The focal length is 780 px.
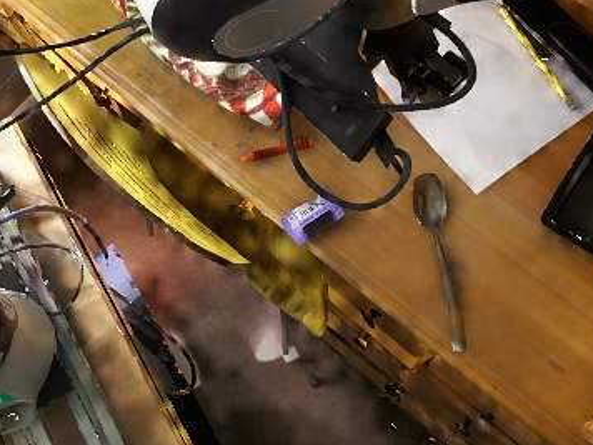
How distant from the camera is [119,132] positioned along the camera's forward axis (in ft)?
4.081

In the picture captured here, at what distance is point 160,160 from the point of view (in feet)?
4.288

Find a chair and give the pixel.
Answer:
(100, 137)

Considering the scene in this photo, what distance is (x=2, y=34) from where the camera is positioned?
4.767 ft

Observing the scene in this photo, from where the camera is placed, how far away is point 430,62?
554mm

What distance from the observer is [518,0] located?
100.6 cm

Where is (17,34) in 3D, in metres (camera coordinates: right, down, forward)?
(-0.491, -0.331, 1.325)

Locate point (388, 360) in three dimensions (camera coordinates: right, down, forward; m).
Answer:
(0.143, 0.220, 1.251)

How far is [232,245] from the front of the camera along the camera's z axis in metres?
1.262

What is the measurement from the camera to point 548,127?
97.1 centimetres

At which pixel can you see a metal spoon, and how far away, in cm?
(425, 189), 94.2 cm

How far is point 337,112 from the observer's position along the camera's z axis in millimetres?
473
